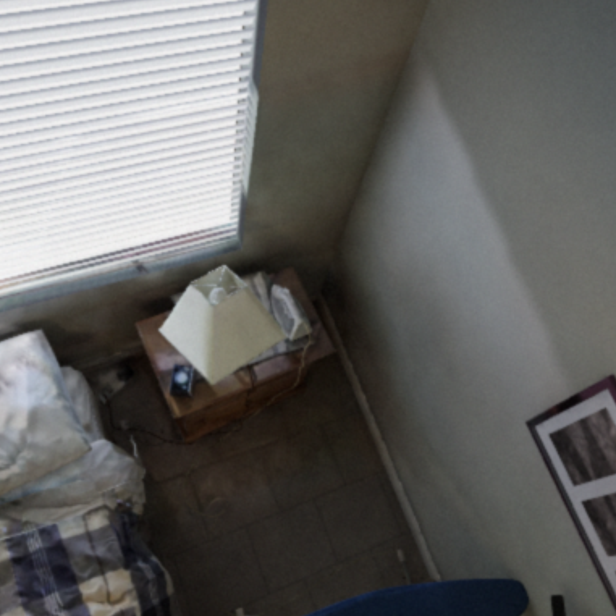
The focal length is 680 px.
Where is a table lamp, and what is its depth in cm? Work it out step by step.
Location: (199, 316)
Edges: (187, 289), (249, 361)
Apparent size = √((249 − 187)² + (361 − 289)²) = 95 px
Physical size ≈ 29.9 cm
Distance = focal length × physical size ÷ apparent size = 680 × 29.9 ÷ 95 = 214.0 cm
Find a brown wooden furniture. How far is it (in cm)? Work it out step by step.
Location: (267, 390)
Edges: (205, 419), (287, 383)
Apparent size = √((287 − 205)² + (419 − 383)²) = 90 px
Physical size ≈ 37.6 cm
Distance = focal length × physical size ÷ apparent size = 680 × 37.6 ÷ 90 = 284.1 cm
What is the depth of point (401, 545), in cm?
308.8
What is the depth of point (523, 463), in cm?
199.7
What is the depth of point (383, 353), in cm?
280.4
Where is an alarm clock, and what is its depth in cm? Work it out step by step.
Location: (178, 382)
Edges: (181, 397), (185, 365)
Apparent size = √((185 − 181)² + (397 − 365)²) = 32 px
Physical size ≈ 11.4 cm
Distance = focal length × physical size ÷ apparent size = 680 × 11.4 ÷ 32 = 242.2 cm
